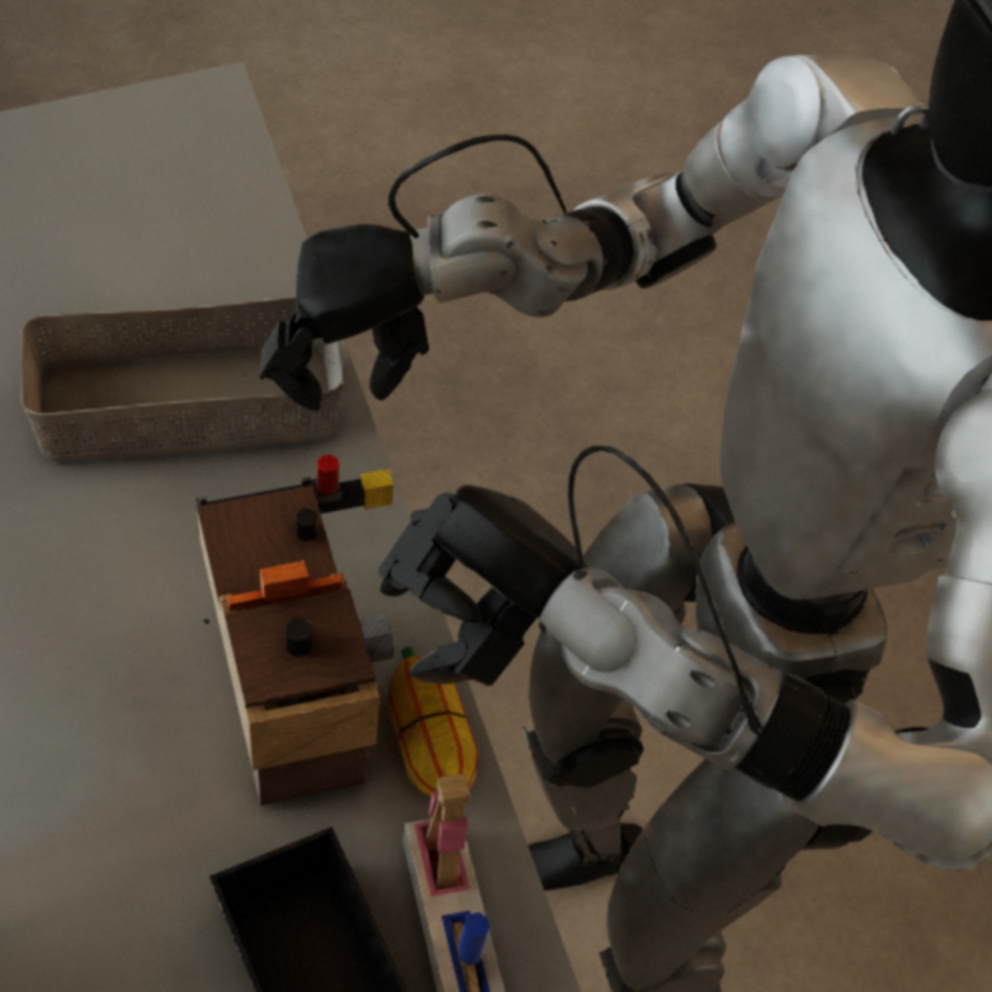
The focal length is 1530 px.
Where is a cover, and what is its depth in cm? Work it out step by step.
Location: (259, 637)
Endpoints: (235, 664), (363, 637)
Apparent size = √((363 - 235)² + (664 - 637)²) = 131 px
True size ≈ 8.0 cm
Depth = focal length × true size / apparent size = 1530 × 8.0 / 131 = 93.4 cm
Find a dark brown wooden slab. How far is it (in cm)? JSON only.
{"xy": [292, 533], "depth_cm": 100.7}
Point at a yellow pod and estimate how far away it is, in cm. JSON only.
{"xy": [426, 701], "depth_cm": 101.1}
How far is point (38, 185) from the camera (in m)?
1.352
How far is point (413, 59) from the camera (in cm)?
260.7
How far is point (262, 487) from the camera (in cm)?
116.6
